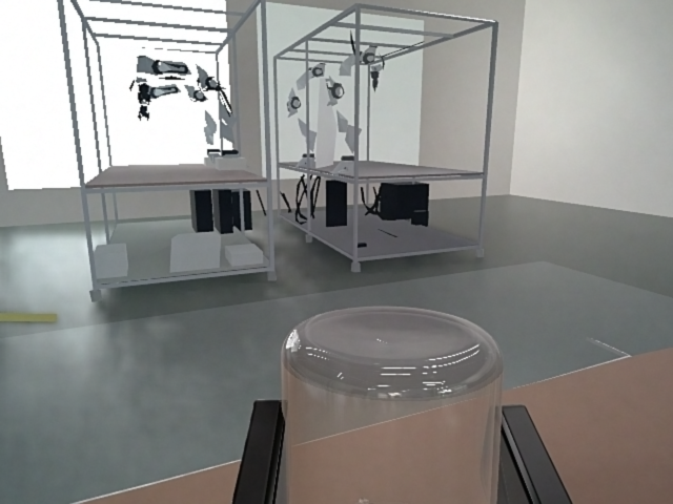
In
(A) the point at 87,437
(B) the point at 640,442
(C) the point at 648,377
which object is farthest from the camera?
(A) the point at 87,437

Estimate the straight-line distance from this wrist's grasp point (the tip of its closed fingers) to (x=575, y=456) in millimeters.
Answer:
401

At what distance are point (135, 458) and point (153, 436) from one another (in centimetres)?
11.8

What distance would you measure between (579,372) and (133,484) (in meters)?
1.353

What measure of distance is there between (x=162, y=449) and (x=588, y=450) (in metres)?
1.484

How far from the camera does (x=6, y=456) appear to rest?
5.102 ft

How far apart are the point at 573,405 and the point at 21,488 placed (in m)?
1.577

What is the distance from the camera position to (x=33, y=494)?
4.560ft

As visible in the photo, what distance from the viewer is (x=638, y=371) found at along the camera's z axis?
0.578m

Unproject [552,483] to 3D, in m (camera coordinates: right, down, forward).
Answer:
(0.036, 0.039, 0.081)

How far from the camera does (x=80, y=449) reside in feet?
5.204

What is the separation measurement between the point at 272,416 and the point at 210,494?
0.337 meters

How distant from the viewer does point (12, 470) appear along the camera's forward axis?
1.486 m

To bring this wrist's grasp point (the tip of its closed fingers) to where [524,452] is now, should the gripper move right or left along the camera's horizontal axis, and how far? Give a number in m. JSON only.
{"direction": "right", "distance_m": 0.023}

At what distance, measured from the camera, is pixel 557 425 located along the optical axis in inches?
18.45

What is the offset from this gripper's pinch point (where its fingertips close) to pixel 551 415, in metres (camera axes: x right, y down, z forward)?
(0.207, 0.126, 0.380)

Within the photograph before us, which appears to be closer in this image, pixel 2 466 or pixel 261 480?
pixel 261 480

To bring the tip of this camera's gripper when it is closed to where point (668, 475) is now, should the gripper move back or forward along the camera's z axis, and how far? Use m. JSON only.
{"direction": "forward", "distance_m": 0.294}

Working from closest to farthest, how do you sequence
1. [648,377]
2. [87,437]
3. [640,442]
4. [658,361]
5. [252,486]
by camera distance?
[252,486]
[640,442]
[648,377]
[658,361]
[87,437]

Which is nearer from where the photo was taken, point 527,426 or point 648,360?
point 527,426

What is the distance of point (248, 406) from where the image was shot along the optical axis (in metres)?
1.839

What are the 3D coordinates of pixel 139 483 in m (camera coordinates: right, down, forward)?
(-0.588, 0.691, 1.432)

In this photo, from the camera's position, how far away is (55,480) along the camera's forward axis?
4.742ft

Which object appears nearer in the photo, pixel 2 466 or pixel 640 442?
pixel 640 442

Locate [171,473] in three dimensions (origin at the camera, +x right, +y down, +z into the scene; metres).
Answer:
(-0.506, 0.681, 1.477)

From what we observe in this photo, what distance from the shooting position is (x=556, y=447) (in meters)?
0.435

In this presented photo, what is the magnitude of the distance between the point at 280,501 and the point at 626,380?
1.948 feet
